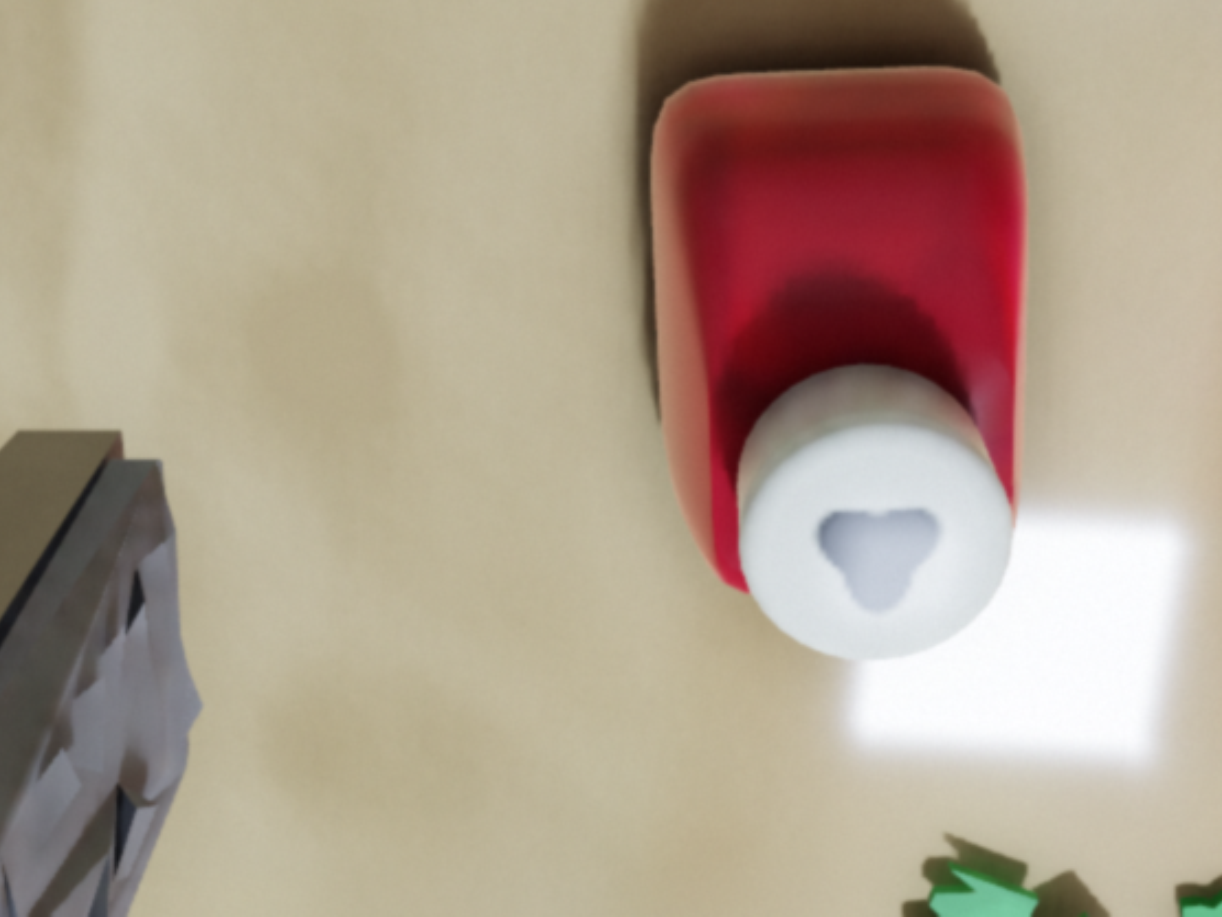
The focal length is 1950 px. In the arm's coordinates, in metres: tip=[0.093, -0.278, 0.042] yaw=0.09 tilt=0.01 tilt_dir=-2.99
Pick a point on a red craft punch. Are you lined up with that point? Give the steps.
Red craft punch: pixel (831, 506)
Spot straight below the gripper: (712, 335)
Gap right in the image ~ 0.006 m
Gap up in the image ~ -0.007 m
Image right, in the arm's axes = (cos(yaw), sin(yaw)) = (cos(0.09), sin(0.09)) = (0.996, 0.090)
Image up, in the arm's axes = (-sin(yaw), cos(yaw)) = (-0.090, 0.996)
Move = gap right * image right + gap up * image up = 0.006 * (0.996, 0.090) + (-0.007) * (-0.090, 0.996) = (0.007, -0.006) m
New position = tip + move = (0.093, -0.278) + (0.007, -0.006) = (0.100, -0.284) m
Length of the move = sqrt(0.007**2 + (-0.006)**2) = 0.009 m
Lined up (within 0.02 m)? 0.009 < 0.02, so yes
